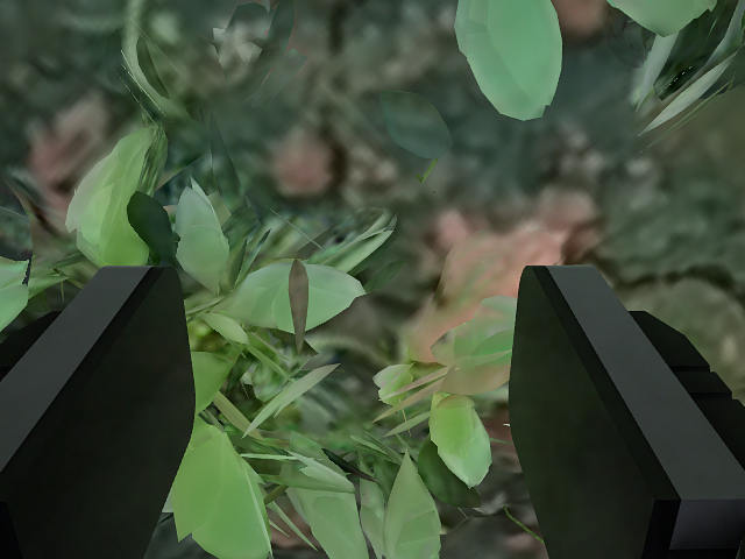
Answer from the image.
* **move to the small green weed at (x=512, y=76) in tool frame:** right by 24 millimeters, up by 22 millimeters and forward by 49 millimeters
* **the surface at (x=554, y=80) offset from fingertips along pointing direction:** 54 millimeters
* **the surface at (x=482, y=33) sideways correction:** right by 20 millimeters
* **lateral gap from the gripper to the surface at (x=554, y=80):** right by 32 millimeters
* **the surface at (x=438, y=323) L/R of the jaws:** right
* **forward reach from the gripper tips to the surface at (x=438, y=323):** 74 millimeters
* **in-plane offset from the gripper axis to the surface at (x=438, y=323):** right by 17 millimeters and down by 36 millimeters
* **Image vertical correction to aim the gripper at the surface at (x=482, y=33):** up
